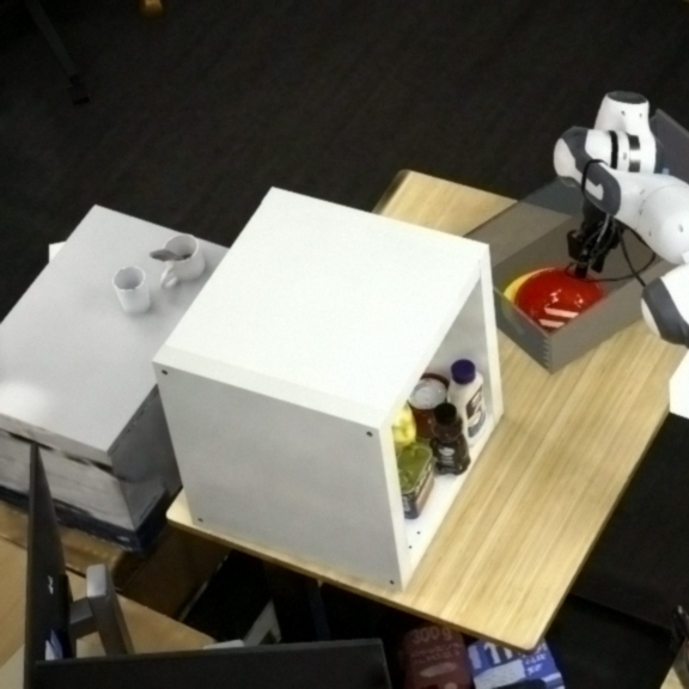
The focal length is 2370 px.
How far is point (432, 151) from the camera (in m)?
6.043
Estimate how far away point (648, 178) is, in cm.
377.5
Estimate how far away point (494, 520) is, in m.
3.928
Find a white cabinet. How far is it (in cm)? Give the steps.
Position in the image: (327, 293)
Edges: (274, 551), (382, 216)
Apparent span = √((382 - 274)² + (551 - 216)²) = 352 px
Physical span ≈ 57.9 cm
Distance = focal length × physical span / apparent span = 2370 × 57.9 / 352 = 389.8 cm
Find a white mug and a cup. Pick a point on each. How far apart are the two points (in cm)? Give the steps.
White mug: at (189, 272), depth ≈ 437.9 cm
Cup: at (134, 291), depth ≈ 430.0 cm
Gap across the image ≈ 9.8 cm
Depth gap = 437.9 - 430.0 = 7.9 cm
Total distance = √(gap across the image² + depth gap²) = √(9.8² + 7.9²) = 12.6 cm
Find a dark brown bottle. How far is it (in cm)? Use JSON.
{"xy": [455, 458], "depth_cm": 391.9}
